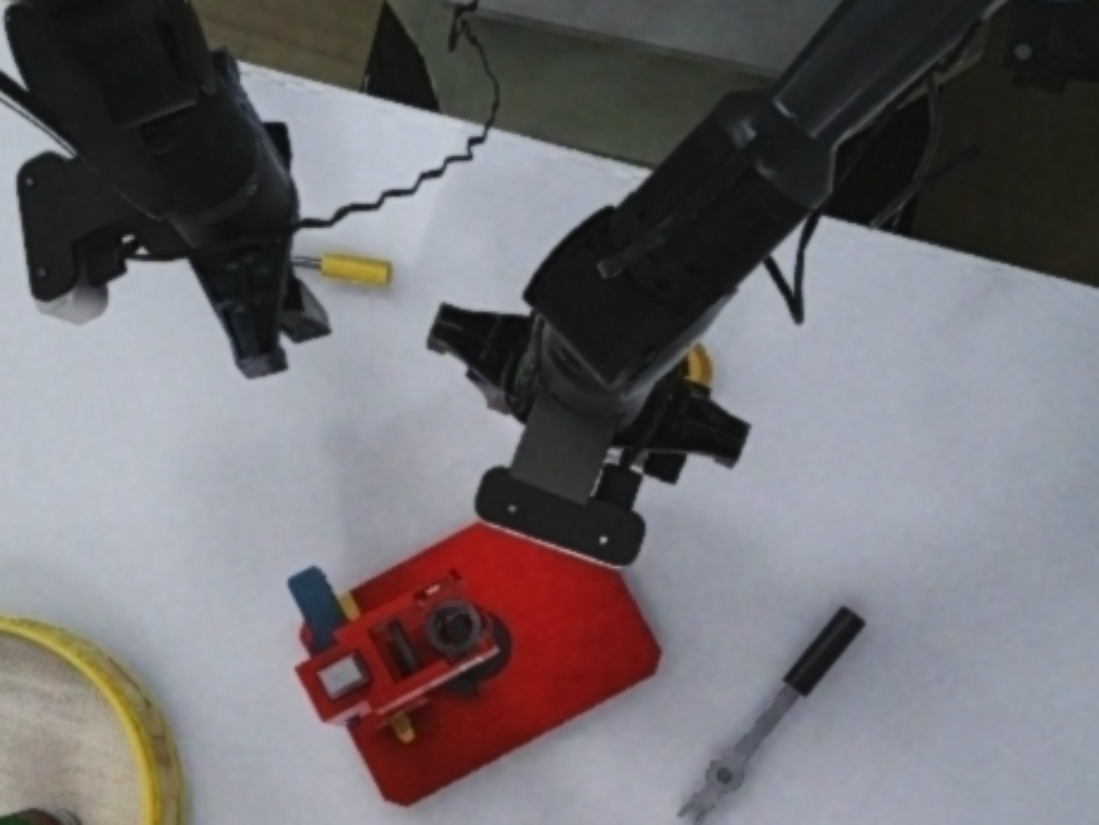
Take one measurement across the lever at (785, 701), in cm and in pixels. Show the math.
True span ≈ 13.2 cm
Edges: (700, 804), (856, 616)
Apparent span = √((856 - 700)² + (804 - 616)²) = 244 px
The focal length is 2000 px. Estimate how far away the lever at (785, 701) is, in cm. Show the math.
Distance from the camera = focal length × true span / apparent span = 2000 × 13.2 / 244 = 108.2 cm
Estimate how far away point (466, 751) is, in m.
1.092
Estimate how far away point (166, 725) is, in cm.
111.1
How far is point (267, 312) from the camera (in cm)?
91.1
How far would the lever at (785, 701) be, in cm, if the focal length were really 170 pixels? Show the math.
Distance from the camera = focal length × true span / apparent span = 170 × 13.2 / 244 = 9.2 cm
